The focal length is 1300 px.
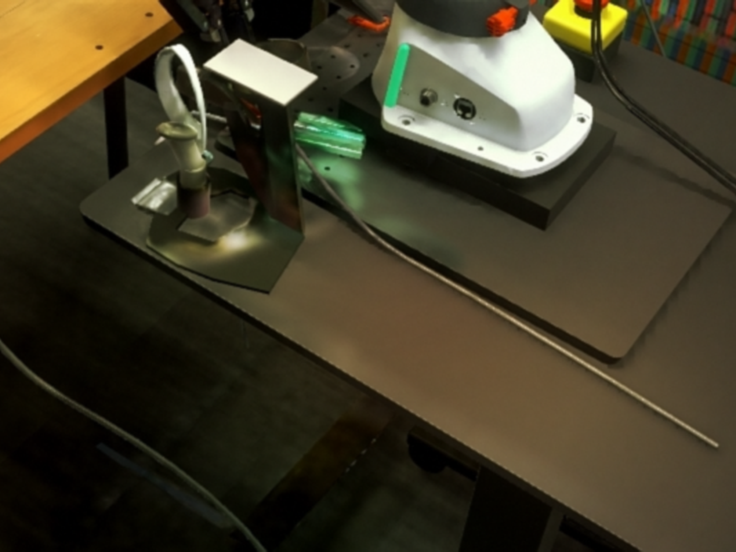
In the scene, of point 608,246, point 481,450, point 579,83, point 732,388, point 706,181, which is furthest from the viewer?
point 579,83

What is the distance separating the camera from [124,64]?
54.41 inches

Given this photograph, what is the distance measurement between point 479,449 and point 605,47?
0.55 meters

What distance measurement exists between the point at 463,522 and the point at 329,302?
3.111ft

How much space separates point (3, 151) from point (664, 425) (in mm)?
678

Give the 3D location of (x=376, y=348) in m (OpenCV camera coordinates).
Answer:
(0.007, 0.063, 1.136)

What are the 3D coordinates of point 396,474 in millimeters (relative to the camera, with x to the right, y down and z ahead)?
(46, 317, 2079)

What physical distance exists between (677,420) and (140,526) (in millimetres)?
1084

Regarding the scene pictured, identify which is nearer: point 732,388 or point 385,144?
point 732,388

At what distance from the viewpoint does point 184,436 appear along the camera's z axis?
209.0cm

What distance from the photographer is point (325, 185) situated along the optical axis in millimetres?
1241

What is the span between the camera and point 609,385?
1.13 meters

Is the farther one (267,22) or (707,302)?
(267,22)

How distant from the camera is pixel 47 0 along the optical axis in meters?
1.42

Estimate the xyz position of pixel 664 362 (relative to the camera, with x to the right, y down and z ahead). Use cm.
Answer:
(26.4, 7.7, 115.7)

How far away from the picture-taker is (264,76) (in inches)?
44.88

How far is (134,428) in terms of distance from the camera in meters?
2.09

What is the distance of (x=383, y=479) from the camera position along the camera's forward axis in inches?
81.47

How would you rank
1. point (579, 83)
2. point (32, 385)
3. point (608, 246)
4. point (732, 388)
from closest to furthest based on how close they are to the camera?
1. point (732, 388)
2. point (608, 246)
3. point (579, 83)
4. point (32, 385)

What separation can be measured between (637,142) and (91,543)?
41.46 inches

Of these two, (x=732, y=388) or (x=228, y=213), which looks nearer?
(x=732, y=388)

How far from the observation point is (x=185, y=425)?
2.11 m

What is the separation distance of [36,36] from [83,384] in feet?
2.93
